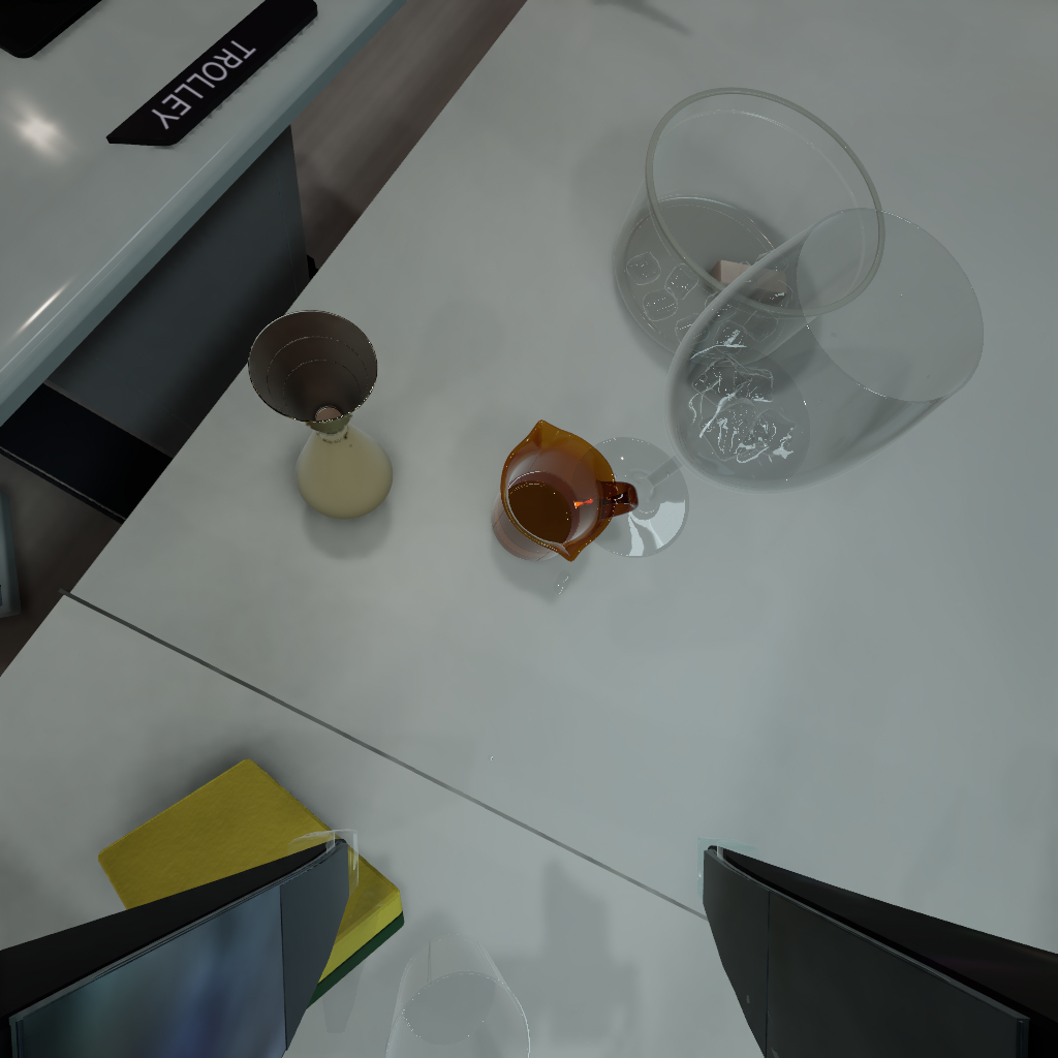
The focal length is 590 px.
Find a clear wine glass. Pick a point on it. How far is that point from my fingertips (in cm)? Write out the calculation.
Where the fingertips would meet: at (542, 861), depth ~ 12.3 cm
Clear wine glass: at (774, 365), depth ~ 17.3 cm
Forward = object depth - fingertip depth = 17.3 - 12.3 = 5.0 cm
Right of the fingertips ~ 6.9 cm
Down from the fingertips ~ -11.8 cm
Distance = sqrt(forward**2 + right**2 + down**2) = sqrt(5.0**2 + 6.9**2 + (-11.8)**2) = 14.6 cm
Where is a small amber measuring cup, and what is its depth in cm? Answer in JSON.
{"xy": [534, 505], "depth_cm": 32.9}
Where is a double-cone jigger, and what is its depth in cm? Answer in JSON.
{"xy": [304, 366], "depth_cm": 23.5}
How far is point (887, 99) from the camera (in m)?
0.496
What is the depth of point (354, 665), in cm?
30.8
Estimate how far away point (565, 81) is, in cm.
42.7
